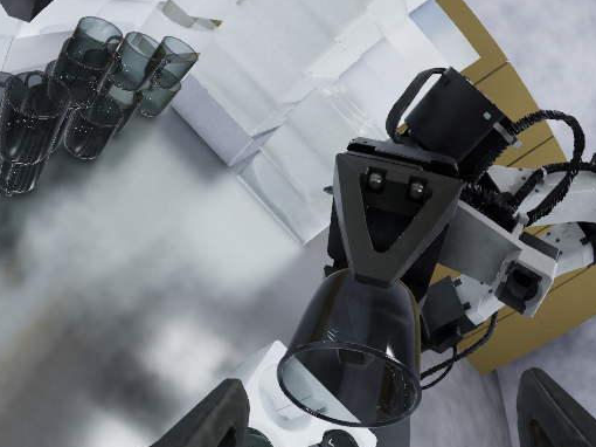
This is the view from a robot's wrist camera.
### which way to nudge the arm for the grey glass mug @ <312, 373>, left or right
Left, judging by the image.

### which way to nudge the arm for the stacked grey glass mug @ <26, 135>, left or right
Left, judging by the image.

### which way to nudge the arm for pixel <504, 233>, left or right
Right, judging by the image.

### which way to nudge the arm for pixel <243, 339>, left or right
Left, judging by the image.

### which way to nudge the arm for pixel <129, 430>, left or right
Left, judging by the image.

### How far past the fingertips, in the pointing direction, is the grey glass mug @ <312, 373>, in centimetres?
About 3.6 centimetres.

